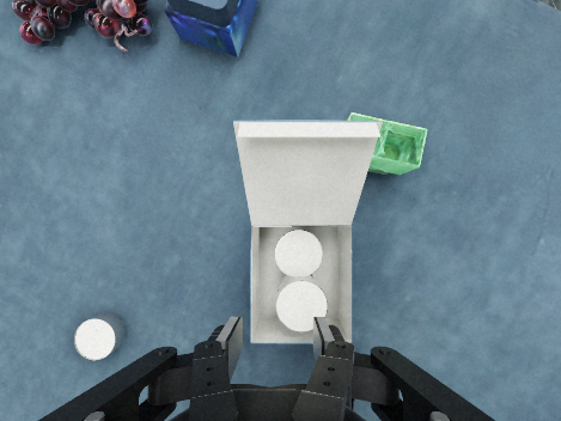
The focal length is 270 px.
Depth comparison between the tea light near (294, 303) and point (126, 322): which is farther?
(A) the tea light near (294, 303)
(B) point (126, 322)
B
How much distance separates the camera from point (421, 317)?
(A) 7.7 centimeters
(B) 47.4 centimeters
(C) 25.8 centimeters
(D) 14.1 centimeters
C
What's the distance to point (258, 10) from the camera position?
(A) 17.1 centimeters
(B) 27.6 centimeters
B
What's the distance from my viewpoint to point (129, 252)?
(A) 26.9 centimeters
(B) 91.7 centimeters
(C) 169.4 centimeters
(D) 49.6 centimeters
A
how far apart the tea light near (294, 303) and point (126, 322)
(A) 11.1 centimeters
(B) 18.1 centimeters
B
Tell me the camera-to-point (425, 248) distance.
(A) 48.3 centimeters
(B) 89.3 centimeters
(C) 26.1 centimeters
C
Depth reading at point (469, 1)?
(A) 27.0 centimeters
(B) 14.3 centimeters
A
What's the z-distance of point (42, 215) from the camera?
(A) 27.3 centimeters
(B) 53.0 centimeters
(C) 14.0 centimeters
A
